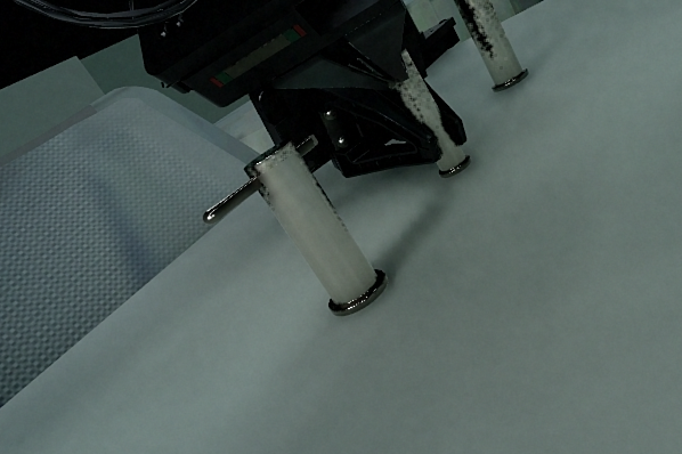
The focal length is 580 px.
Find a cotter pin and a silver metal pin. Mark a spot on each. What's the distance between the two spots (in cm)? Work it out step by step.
Cotter pin: pixel (256, 185), depth ~ 20.0 cm
Silver metal pin: pixel (340, 251), depth ~ 21.0 cm
Difference across the image ~ 3.7 cm
Depth difference = 21.0 - 20.0 = 1.0 cm
Distance = sqrt(difference across the image**2 + depth difference**2) = sqrt(3.7**2 + 1.0**2) = 3.8 cm
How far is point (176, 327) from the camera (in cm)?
32.4
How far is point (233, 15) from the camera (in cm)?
16.7
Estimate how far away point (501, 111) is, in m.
0.34
